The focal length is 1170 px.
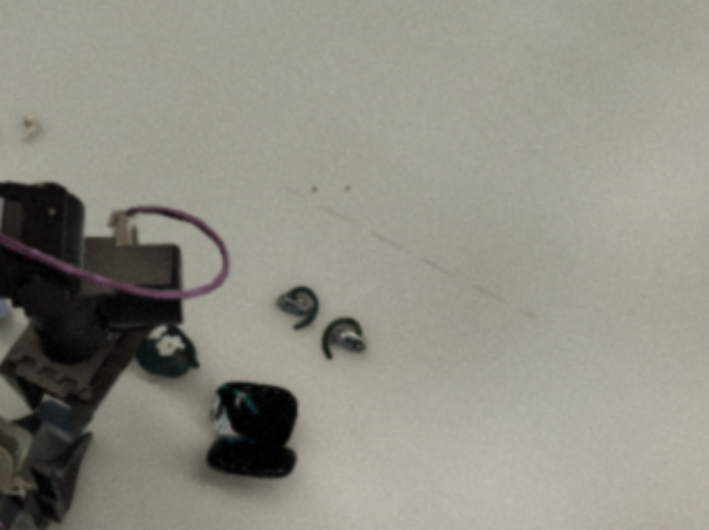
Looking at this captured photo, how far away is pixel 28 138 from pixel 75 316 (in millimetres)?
404

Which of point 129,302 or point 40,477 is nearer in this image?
point 129,302

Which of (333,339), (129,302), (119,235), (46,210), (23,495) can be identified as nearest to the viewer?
(46,210)

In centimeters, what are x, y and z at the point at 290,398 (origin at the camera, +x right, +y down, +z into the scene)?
(-6.0, 12.4, 108.3)

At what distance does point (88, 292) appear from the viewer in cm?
88.1

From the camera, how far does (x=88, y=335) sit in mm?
953

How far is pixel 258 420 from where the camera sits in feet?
3.558

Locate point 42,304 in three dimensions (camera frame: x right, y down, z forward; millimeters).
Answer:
(-230, 29, 859)

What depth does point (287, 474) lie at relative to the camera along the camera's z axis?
1050mm

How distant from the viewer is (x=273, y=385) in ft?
3.581

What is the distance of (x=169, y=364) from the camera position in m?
1.108

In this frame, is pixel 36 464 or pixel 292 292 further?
pixel 292 292

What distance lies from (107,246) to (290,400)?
26.4 cm

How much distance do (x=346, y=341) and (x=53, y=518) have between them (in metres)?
0.320

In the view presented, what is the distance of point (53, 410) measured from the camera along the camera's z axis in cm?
105.7

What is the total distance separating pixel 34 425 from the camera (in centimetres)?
107.9

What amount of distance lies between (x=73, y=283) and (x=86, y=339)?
0.393 feet

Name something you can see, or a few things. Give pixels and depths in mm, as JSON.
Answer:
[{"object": "black earhook earbud", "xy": [346, 341], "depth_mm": 1143}, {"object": "open black earbud case", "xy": [254, 449], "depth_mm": 1071}]
